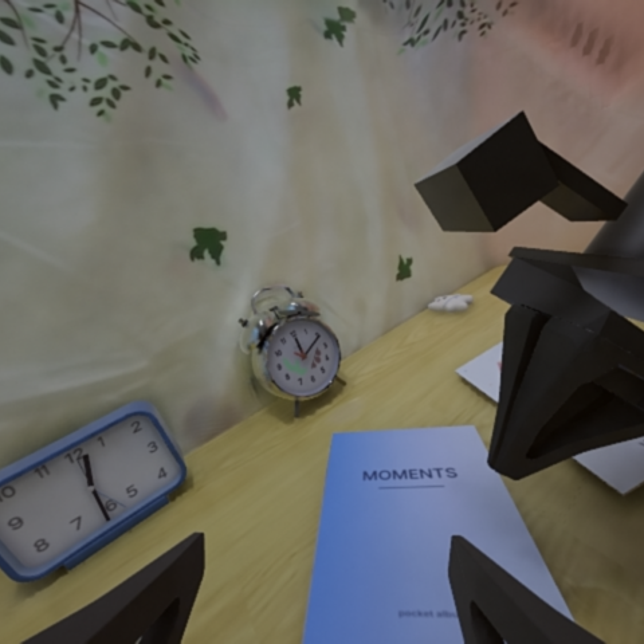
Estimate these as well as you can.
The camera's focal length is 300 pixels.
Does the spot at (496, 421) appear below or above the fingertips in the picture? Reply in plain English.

In the picture, the spot at (496, 421) is above the fingertips.

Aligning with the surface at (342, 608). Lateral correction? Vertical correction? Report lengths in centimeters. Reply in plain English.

The offset is 0.6 cm right and 7.6 cm down.

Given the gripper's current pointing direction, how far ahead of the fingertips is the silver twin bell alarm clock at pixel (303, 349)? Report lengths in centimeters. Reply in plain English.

Something like 28.9 cm.

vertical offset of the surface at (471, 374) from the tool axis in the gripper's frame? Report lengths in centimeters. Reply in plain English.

The gripper's vertical error to the surface at (471, 374), expressed in its own frame, is 1.6 cm down.

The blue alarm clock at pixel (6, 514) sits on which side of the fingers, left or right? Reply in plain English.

Hmm, left.

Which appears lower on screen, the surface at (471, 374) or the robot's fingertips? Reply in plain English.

The robot's fingertips are lower in the 2D image.

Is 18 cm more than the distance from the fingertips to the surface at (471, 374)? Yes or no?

no

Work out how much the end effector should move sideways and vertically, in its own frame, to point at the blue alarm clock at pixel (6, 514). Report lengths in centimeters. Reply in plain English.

In the gripper's frame, pointing the fingers straight at the blue alarm clock at pixel (6, 514) calls for a shift of 27.5 cm left and 11.1 cm down.

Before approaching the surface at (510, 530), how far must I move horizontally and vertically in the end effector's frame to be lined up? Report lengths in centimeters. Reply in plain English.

In gripper coordinates, pointing the fingers straight at the surface at (510, 530) calls for a shift of 10.0 cm right and 5.6 cm down.

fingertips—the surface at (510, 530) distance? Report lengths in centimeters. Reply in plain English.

That's about 13.6 cm.

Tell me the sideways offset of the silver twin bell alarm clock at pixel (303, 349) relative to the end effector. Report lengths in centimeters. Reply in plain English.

Just about 4.1 cm left.

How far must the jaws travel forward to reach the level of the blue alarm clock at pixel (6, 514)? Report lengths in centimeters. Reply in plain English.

14.3 cm or so.

